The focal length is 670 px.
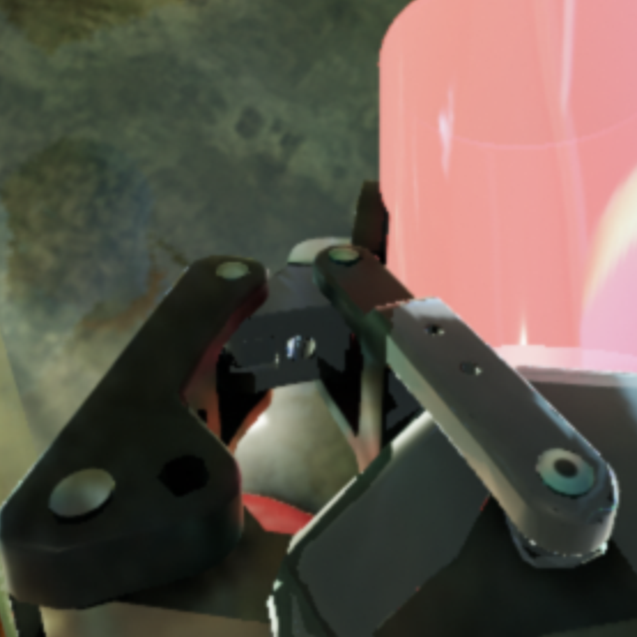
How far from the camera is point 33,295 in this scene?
22.1cm

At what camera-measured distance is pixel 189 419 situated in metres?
0.086

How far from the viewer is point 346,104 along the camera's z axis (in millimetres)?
217

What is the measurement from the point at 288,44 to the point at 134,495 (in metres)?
0.184

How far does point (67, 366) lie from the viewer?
8.50 inches

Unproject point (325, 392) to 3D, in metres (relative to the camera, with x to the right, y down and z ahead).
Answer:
(0.002, 0.012, 0.126)

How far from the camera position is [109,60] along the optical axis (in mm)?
230

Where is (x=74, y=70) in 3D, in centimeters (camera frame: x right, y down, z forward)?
(-8.2, -8.6, 23.1)

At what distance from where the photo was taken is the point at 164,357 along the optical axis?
9.6 cm

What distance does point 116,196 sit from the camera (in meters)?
0.222

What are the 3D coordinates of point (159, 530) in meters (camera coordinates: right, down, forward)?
(-0.015, 0.020, 0.074)

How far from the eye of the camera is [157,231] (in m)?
0.219

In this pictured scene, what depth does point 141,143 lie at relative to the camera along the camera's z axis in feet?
0.734

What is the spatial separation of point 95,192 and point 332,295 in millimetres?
138

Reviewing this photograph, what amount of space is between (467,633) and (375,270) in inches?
2.44
